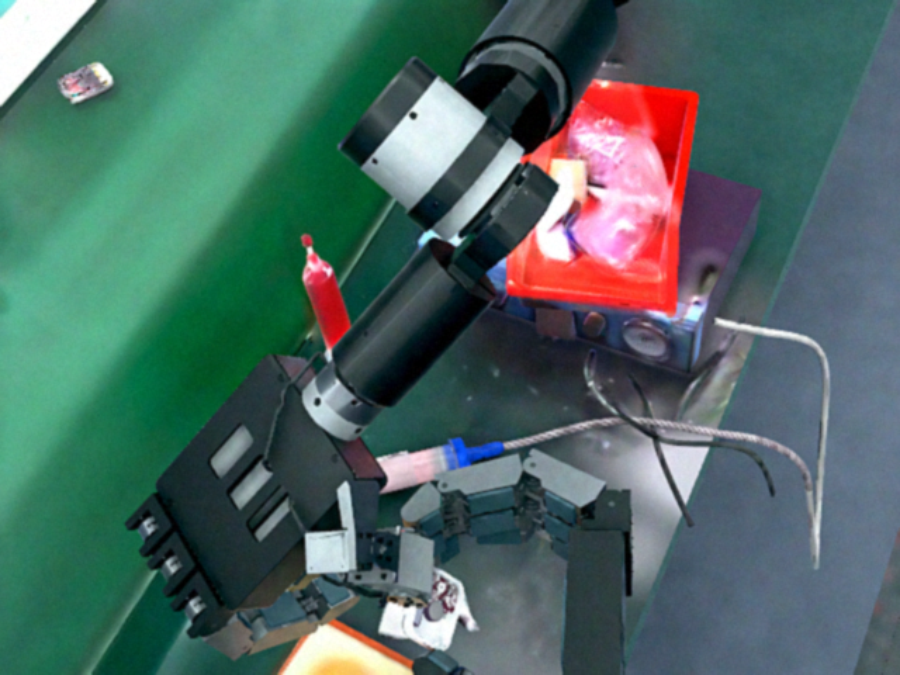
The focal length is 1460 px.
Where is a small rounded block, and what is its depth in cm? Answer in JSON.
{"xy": [73, 89], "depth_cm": 153.6}
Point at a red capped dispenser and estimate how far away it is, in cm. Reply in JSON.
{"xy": [318, 279], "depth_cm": 120.7}
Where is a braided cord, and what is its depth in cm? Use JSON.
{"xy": [667, 425], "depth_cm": 123.0}
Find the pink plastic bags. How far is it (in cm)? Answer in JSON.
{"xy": [603, 145], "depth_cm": 129.1}
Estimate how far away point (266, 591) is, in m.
0.87
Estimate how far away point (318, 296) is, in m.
1.22
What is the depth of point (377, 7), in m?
1.60
